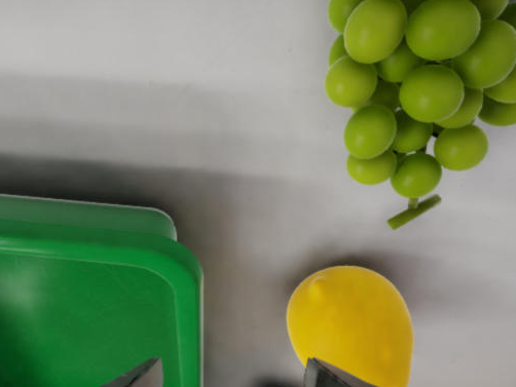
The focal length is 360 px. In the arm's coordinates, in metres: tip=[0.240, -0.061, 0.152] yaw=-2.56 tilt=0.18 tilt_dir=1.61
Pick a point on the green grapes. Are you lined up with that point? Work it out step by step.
Green grapes: pixel (387, 44)
Going straight down, the gripper lands at: (248, 169)
Offset right in the picture ≈ 0.043 m
Offset up in the picture ≈ 0.083 m
Picture right, in the arm's axes = (cos(yaw), sin(yaw)) = (cos(-2.56), sin(-2.56)) = (-0.836, -0.549)
Picture up, in the arm's axes = (-sin(yaw), cos(yaw)) = (0.549, -0.836)
Move = offset right × picture right + offset up × picture up = 0.043 × (-0.836, -0.549) + 0.083 × (0.549, -0.836) = (0.010, -0.093) m
Target = tip + move = (0.240, -0.061) + (0.010, -0.093) = (0.250, -0.154) m
Length of the move = √(0.010² + (-0.093)²) = 0.094 m
Lined up (within 0.02 m)? 0.094 ≥ 0.02, so no
